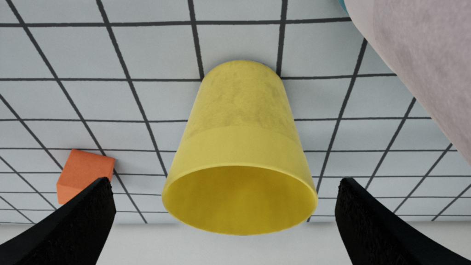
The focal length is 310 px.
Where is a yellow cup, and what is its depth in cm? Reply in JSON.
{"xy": [210, 179], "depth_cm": 19.6}
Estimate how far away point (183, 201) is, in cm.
17.5
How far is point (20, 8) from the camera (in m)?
0.17
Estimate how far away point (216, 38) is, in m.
0.18
